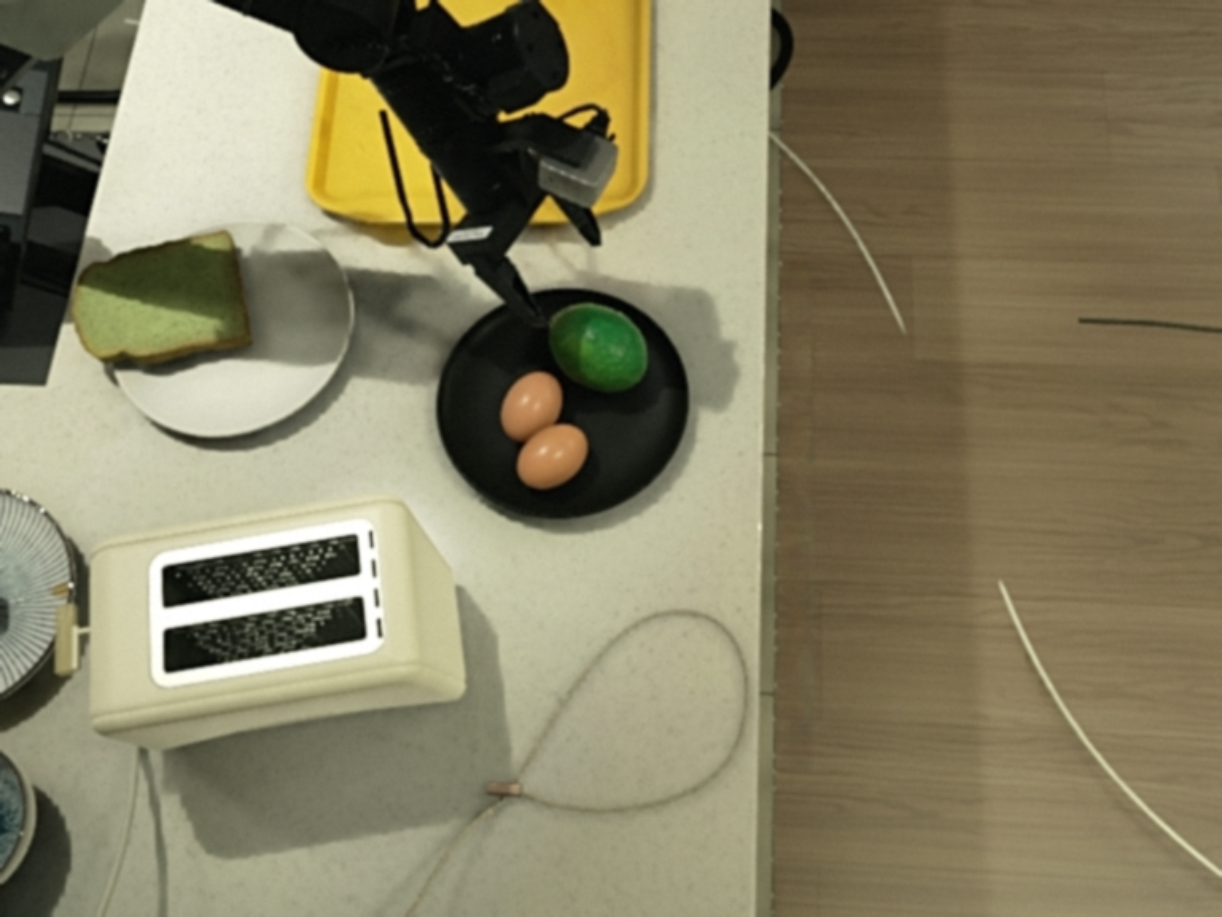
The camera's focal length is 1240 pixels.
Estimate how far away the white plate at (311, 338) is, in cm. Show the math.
Physical size ≈ 20.0 cm
Edges: (188, 434), (297, 229)
Size in pixels = √((297 − 188)² + (434 − 229)²) = 232 px
Depth = focal length × physical size ÷ size in pixels = 1240 × 20.0 ÷ 232 = 106.9 cm
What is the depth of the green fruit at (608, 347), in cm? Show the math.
Physical size ≈ 7.5 cm
Edges: (550, 347), (645, 347)
Size in pixels = 645 − 550 = 95 px
Depth = focal length × physical size ÷ size in pixels = 1240 × 7.5 ÷ 95 = 97.9 cm
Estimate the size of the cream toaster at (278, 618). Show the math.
Physical size ≈ 26.2 cm
Edges: (55, 656), (454, 589)
Size in pixels = √((454 − 55)² + (656 − 589)²) = 405 px
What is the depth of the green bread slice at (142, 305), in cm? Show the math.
Physical size ≈ 13.7 cm
Edges: (73, 319), (244, 286)
Size in pixels = √((244 − 73)² + (319 − 286)²) = 174 px
Depth = focal length × physical size ÷ size in pixels = 1240 × 13.7 ÷ 174 = 97.6 cm
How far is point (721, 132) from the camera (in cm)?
110.1
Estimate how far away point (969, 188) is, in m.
2.066
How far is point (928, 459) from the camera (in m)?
1.885
